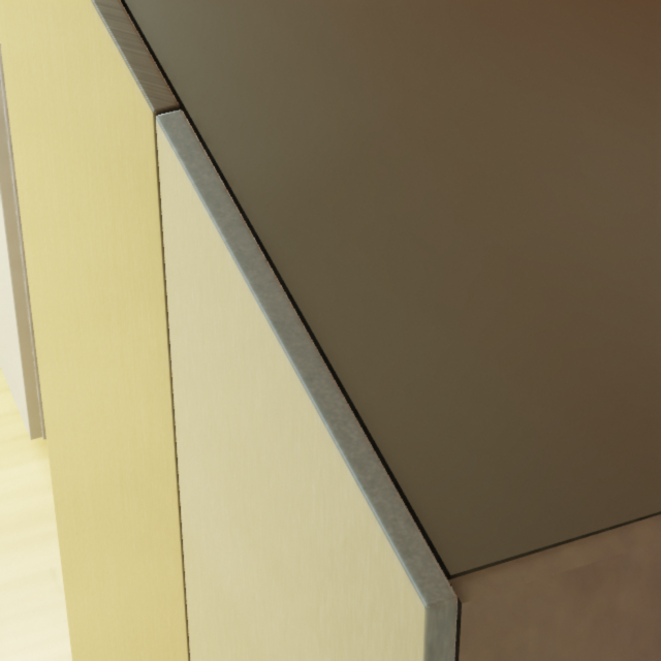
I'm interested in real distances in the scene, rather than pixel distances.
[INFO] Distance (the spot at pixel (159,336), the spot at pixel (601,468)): 0.5 m.
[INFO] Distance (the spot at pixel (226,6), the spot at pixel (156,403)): 0.3 m.
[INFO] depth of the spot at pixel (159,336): 1.8 m.
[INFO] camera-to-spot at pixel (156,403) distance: 1.9 m.
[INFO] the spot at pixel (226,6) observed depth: 1.7 m.
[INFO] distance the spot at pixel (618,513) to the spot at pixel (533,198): 0.3 m.
